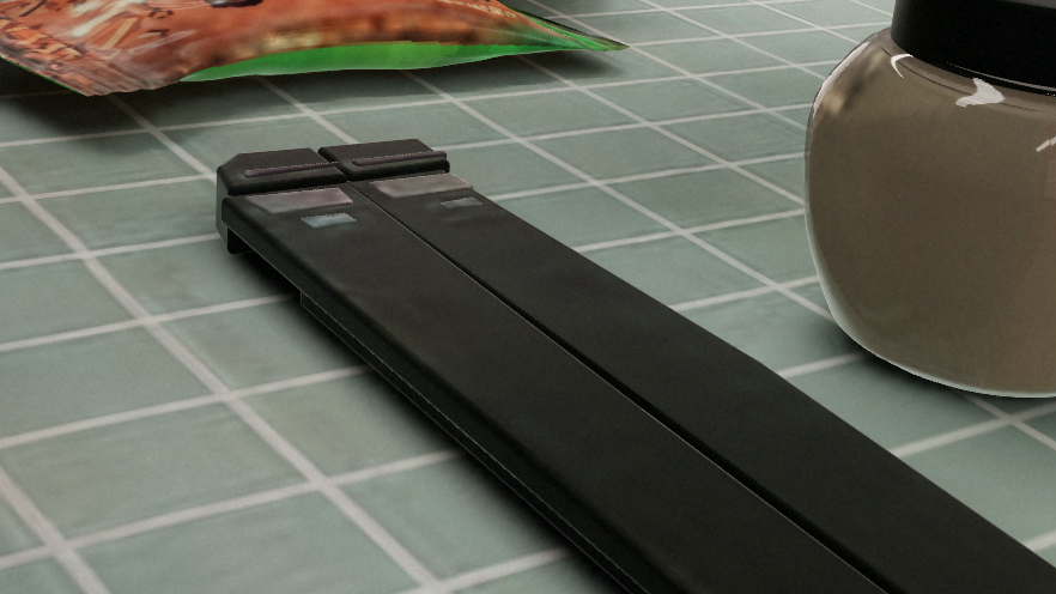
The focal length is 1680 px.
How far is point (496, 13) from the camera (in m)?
0.544
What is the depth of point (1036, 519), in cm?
32.0
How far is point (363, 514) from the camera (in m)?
0.295
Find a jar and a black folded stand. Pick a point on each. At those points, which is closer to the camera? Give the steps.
Jar: at (936, 277), depth ≈ 34.5 cm
Black folded stand: at (703, 462), depth ≈ 29.4 cm
Compare the depths: 29.4 < 34.5
Closer: black folded stand
